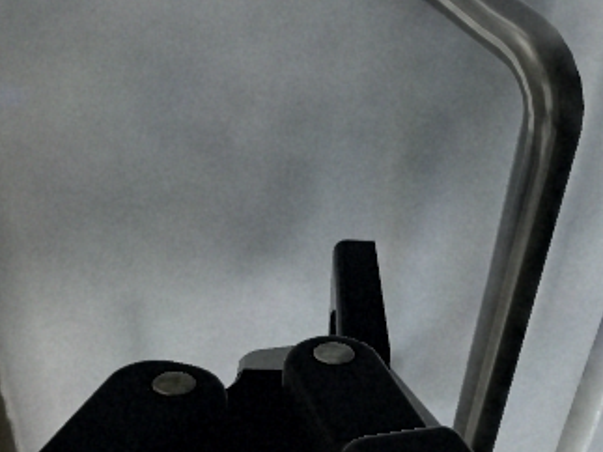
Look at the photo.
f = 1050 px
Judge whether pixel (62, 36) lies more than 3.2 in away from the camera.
yes
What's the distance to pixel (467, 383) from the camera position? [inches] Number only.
7.3
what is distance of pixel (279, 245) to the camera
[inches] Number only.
7.2
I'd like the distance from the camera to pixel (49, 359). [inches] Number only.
6.6
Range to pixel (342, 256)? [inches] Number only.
6.2
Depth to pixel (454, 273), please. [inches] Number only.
8.6
